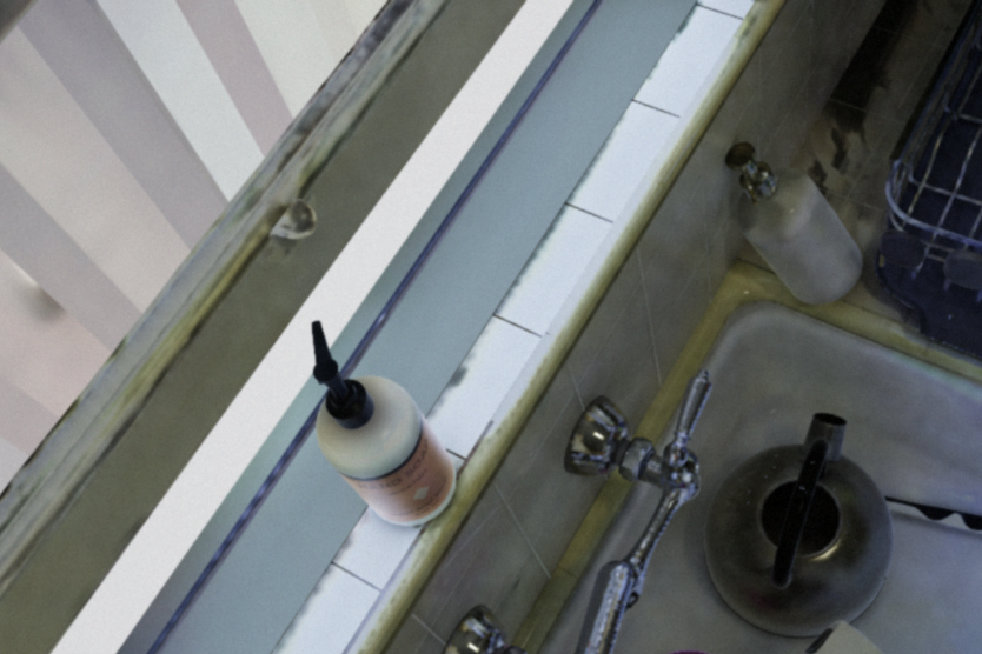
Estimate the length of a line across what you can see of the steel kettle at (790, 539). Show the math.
True size ≈ 18.9 cm
Edge pixels: (711, 580), (882, 493)
Size in the image = √((882 − 711)² + (580 − 493)²) = 192 px
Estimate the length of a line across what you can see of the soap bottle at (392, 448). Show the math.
True size ≈ 6.4 cm
Edge pixels: (348, 482), (428, 422)
Size in the image = √((428 − 348)² + (482 − 422)²) = 100 px
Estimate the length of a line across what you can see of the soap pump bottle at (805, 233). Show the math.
True size ≈ 7.6 cm
Edge pixels: (766, 263), (834, 212)
Size in the image = √((834 − 766)² + (263 − 212)²) = 85 px
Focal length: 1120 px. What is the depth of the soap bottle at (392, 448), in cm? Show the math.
Distance from the camera = focal length × true size / size in the image = 1120 × 6.4 / 100 = 71.7 cm
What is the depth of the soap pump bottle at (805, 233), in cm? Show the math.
Distance from the camera = focal length × true size / size in the image = 1120 × 7.6 / 85 = 100.1 cm
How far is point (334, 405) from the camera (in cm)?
66.3
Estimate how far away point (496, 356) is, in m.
0.831
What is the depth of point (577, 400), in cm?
90.3
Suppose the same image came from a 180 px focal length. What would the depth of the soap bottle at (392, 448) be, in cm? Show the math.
Distance from the camera = focal length × true size / size in the image = 180 × 6.4 / 100 = 11.5 cm
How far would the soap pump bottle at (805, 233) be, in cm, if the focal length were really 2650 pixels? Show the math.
Distance from the camera = focal length × true size / size in the image = 2650 × 7.6 / 85 = 236.9 cm
